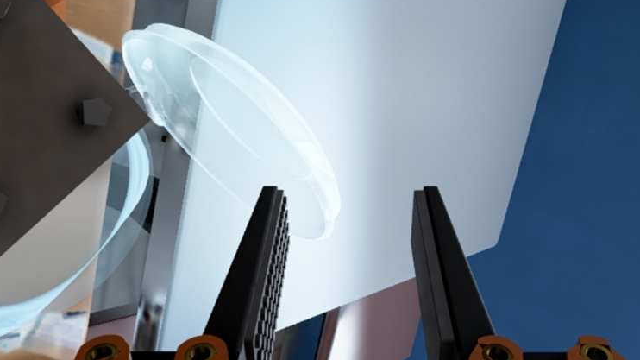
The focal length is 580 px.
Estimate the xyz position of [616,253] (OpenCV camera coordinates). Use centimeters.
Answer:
(59.6, 14.8, 112.7)

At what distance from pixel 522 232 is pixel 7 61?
1273 millimetres

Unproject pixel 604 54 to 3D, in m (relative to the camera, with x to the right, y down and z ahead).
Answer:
(0.558, -0.245, 1.102)

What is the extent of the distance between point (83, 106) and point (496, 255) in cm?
129.7

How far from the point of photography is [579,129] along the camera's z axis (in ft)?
3.758

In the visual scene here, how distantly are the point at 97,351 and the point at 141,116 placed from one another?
0.192 ft

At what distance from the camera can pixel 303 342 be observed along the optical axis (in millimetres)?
1674

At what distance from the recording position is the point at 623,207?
43.70 inches

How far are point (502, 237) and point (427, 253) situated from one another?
3.913 feet

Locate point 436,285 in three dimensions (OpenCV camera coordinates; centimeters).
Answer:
(2.8, 2.5, 13.5)

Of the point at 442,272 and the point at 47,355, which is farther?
the point at 47,355

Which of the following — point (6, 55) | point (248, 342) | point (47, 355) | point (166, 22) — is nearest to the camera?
point (6, 55)

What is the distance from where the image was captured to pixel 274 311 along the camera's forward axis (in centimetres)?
14.8

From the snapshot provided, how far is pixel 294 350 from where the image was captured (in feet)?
5.574

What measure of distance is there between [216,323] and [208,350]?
0.040 feet

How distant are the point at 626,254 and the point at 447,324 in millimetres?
1156

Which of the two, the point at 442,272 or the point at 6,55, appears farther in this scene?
the point at 442,272

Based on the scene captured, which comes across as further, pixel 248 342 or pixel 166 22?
pixel 166 22

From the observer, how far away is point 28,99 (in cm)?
7.1

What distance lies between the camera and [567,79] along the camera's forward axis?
115.0 cm

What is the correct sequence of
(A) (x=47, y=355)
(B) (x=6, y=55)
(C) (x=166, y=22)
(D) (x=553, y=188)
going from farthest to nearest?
1. (D) (x=553, y=188)
2. (C) (x=166, y=22)
3. (A) (x=47, y=355)
4. (B) (x=6, y=55)

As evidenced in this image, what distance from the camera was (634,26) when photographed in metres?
1.064

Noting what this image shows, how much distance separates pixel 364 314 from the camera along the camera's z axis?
103.4 centimetres
